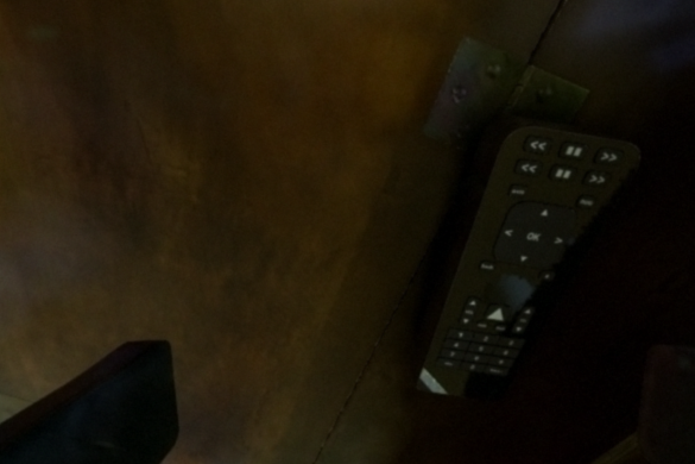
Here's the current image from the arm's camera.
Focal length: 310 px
Q1. How much farther forward along the approach axis is the black remote control @ <575, 173> than the fingertips?
A1. About 6.1 cm

Q2. Tell me how far the end effector's fingertips are from the spot at pixel <569, 26>.
A2. About 14.5 cm

Q3. Where is the black remote control @ <575, 173> left-right relative to the gripper fingers, and how far?
A3. Right 7.6 cm

